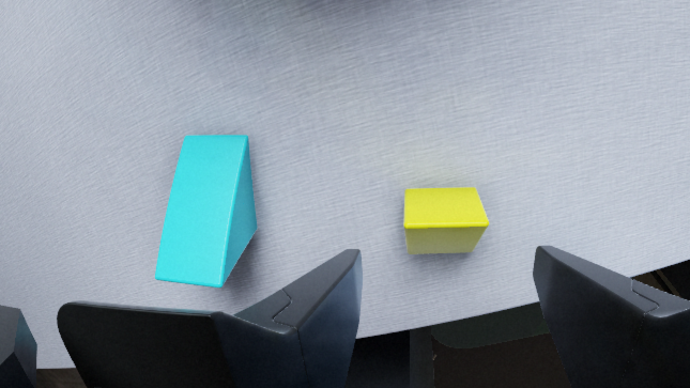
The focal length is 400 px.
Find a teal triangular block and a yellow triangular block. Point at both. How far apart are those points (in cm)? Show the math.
Teal triangular block: at (218, 188), depth ~ 13.3 cm
Yellow triangular block: at (453, 221), depth ~ 12.5 cm
Difference across the image ~ 8.3 cm
Depth difference = 13.3 - 12.5 = 0.8 cm
Straight-line distance = sqrt(difference across the image**2 + depth difference**2) = sqrt(8.3**2 + 0.8**2) = 8.3 cm
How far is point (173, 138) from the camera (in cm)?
14.0
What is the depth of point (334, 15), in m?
0.119
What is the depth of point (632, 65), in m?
0.124
